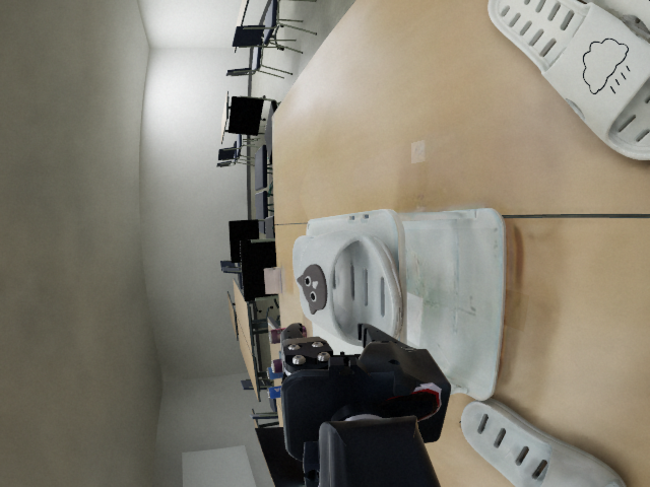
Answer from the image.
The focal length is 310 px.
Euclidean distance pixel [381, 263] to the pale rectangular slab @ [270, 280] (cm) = 119.3
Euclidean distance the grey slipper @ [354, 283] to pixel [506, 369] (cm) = 23.0
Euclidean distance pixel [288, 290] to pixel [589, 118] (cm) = 120.3
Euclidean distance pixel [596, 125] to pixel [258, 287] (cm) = 204.5
